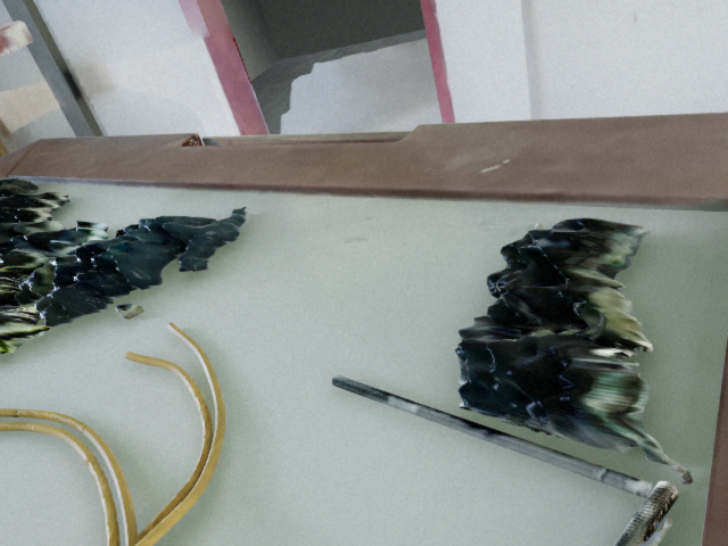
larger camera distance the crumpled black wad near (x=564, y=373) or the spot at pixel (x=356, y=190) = spot at pixel (x=356, y=190)
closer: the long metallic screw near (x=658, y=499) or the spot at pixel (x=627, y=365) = long metallic screw near (x=658, y=499)
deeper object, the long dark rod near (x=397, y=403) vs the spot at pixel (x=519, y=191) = spot at pixel (x=519, y=191)
